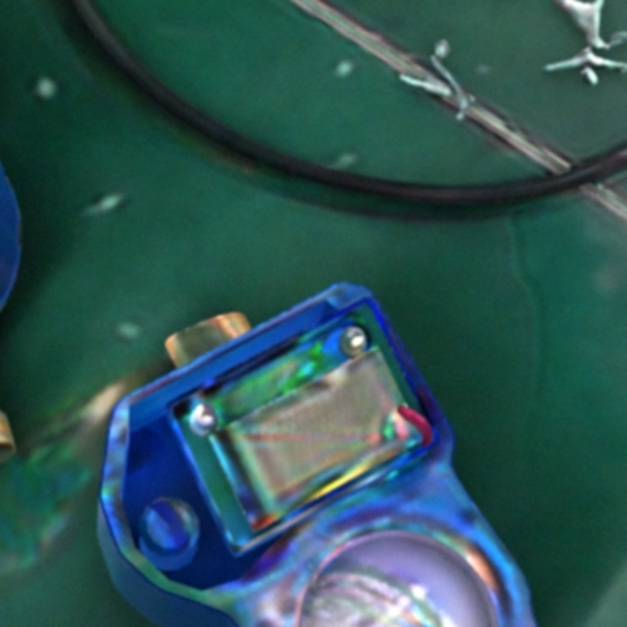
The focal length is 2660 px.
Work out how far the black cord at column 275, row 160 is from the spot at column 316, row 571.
Looks like 18.2 centimeters.
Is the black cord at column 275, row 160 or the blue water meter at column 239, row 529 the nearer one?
The blue water meter is the nearer one.
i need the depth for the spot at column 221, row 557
It's about 81.3 centimeters away.
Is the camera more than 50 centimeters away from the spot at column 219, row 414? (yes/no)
yes
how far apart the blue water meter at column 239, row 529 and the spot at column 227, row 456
The distance is about 2.2 centimeters.
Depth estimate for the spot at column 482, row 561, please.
77.8 centimeters.
